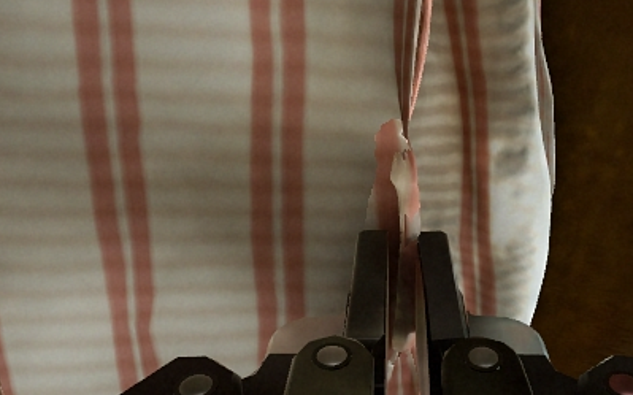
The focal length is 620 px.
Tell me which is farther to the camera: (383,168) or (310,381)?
(383,168)

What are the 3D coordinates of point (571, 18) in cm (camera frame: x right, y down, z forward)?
(7.2, -5.1, 16.7)

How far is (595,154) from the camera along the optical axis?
0.604 feet

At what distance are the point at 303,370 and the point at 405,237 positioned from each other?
42 millimetres

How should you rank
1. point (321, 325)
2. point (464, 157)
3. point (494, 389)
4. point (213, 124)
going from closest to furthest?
point (494, 389), point (321, 325), point (213, 124), point (464, 157)

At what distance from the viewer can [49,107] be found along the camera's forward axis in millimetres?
122

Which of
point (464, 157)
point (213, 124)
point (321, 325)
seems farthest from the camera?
point (464, 157)

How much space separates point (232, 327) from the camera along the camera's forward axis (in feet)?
0.485

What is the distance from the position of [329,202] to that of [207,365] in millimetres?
52

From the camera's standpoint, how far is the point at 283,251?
14.0 centimetres

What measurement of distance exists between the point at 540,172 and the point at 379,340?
0.105m

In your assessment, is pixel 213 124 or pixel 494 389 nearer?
pixel 494 389

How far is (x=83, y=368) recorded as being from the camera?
5.79 inches

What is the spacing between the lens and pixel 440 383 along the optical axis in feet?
0.299

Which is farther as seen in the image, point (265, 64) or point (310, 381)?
point (265, 64)

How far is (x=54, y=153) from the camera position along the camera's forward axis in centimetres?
12.6

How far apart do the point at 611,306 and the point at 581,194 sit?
46mm

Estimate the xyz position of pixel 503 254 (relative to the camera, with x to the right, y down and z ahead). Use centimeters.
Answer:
(5.9, 1.8, 19.4)

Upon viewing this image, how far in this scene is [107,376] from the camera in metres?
0.149

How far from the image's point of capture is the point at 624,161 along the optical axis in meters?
0.184

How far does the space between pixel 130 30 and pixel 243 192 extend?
39 mm

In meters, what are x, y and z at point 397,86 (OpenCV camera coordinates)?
(0.016, -0.022, 0.124)

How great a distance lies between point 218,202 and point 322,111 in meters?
0.030
